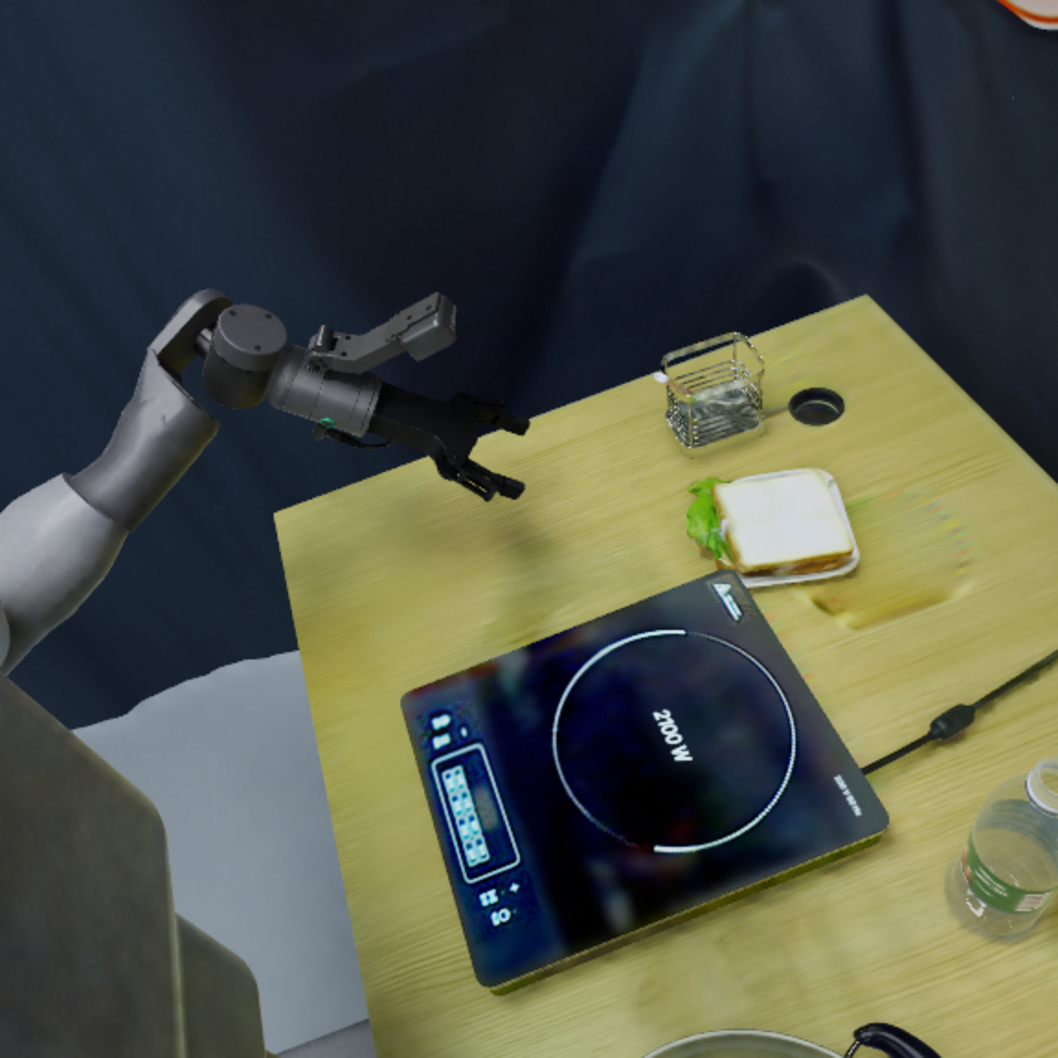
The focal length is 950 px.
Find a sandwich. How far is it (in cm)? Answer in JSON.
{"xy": [739, 528], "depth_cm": 95.7}
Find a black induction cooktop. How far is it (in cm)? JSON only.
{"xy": [618, 827], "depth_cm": 78.4}
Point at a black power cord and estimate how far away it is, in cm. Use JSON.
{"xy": [965, 717], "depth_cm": 80.8}
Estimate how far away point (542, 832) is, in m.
0.794
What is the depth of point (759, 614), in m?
0.883
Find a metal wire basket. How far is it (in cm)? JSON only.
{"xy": [691, 432], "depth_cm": 105.4}
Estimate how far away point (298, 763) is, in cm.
180.9
